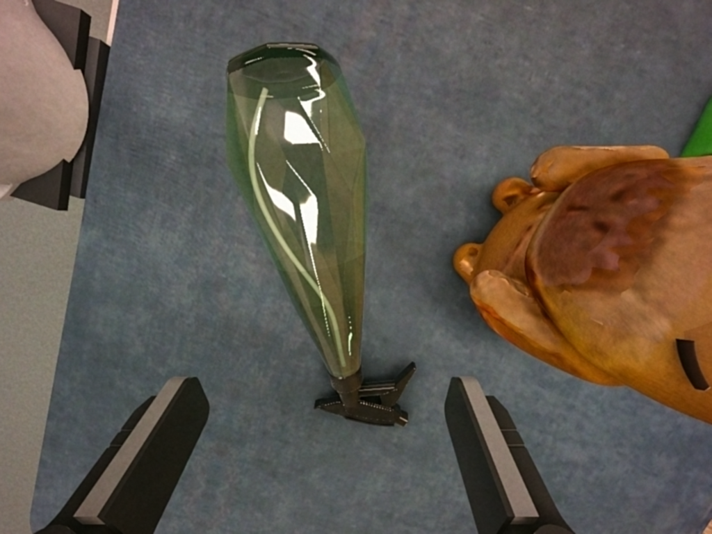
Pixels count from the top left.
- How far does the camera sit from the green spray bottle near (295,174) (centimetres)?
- It's roughly 15.6 centimetres from the lens.
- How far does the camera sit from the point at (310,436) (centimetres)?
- It's roughly 29.0 centimetres from the lens.
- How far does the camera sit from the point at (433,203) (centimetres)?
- It's roughly 24.6 centimetres from the lens.
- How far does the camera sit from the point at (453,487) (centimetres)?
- It's roughly 29.4 centimetres from the lens.
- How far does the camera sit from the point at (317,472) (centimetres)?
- It's roughly 29.7 centimetres from the lens.
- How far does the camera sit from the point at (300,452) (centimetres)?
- It's roughly 29.4 centimetres from the lens.
